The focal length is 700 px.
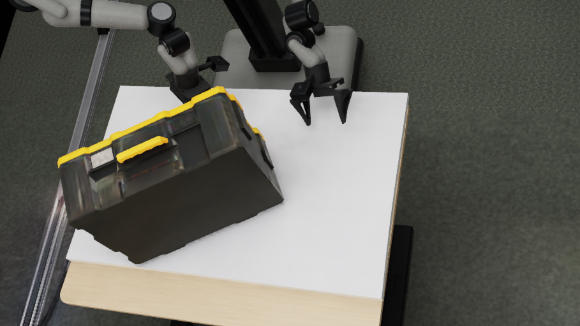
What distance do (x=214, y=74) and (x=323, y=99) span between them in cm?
97.2

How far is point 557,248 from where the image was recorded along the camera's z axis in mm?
1996

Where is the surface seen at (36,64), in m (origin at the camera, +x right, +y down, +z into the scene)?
(-1.051, -0.408, 2.890)

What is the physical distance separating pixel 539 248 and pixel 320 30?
961mm

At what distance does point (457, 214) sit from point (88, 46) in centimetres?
164.7

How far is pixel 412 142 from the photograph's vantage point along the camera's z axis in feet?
7.422

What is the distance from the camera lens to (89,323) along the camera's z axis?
232.2 centimetres

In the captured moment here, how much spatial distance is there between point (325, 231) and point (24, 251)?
55.52 inches

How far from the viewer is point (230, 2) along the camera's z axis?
1.976 metres

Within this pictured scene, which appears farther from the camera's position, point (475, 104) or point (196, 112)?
point (475, 104)

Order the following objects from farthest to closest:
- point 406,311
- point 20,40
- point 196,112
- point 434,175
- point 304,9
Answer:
point 20,40, point 434,175, point 406,311, point 304,9, point 196,112

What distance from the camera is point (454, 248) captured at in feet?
6.825

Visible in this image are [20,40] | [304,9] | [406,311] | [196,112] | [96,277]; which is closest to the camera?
[196,112]

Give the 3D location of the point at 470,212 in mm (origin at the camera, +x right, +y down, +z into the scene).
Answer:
(548, 151, 2112)

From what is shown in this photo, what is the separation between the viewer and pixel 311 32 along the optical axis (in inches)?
62.65

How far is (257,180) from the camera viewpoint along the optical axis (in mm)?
1498

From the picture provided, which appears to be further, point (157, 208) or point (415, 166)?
point (415, 166)

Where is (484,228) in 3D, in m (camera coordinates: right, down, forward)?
(0.582, 0.195, 2.080)

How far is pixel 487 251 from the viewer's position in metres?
2.050

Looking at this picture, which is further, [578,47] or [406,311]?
[578,47]

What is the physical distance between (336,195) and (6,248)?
4.908 ft

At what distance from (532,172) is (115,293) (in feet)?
4.153

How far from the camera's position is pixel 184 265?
1.642 meters
